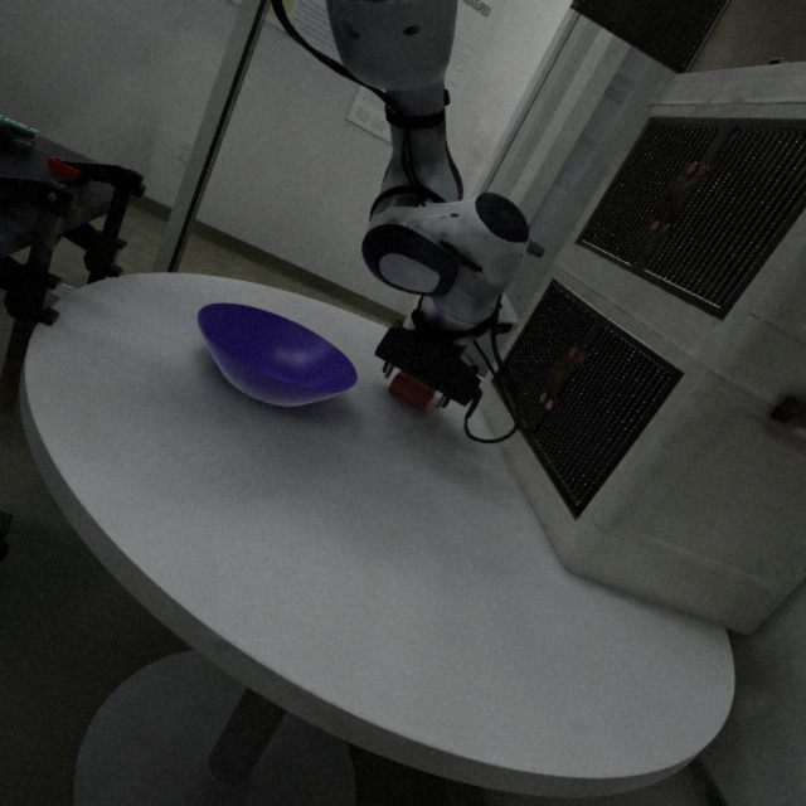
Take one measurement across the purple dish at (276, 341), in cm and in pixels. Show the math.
True size: about 18.2 cm
Opposite edges: (196, 320), (340, 392)
Size in the image = sqrt((340 - 196)^2 + (392 - 320)^2) = 161 px
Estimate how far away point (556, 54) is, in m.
1.829
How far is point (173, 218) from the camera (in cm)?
208.3
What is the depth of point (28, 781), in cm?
90.6
